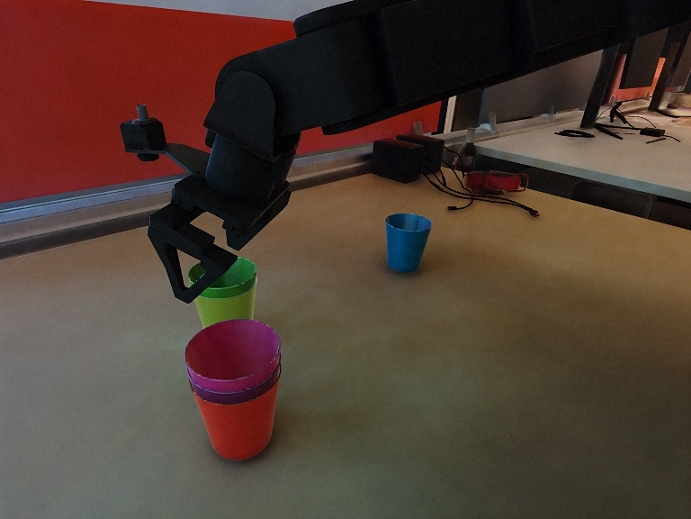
What distance is the blue plastic cup seen at (415, 236) from the camera at, in cm?
Answer:
66.5
Depth-wise, the black box seen at (390, 150) or the red plastic cup seen at (247, 429): which comes first?
Answer:
red plastic cup
Is the pink plastic cup seen at (219, 355) more than 84 cm from where the picture was taken? Return a boolean.
Answer:
False
The red plastic cup seen at (247, 429) from the black box seen at (390, 150), distance, in cm?
Answer:
96.1
